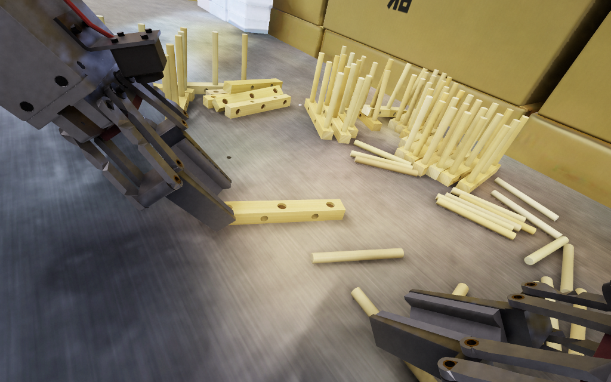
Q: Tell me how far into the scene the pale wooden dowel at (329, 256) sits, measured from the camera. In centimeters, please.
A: 25.6 centimeters
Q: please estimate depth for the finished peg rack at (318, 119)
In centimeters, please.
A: 48.3 centimeters
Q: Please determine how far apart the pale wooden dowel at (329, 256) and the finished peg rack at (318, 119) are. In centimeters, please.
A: 29.0 centimeters
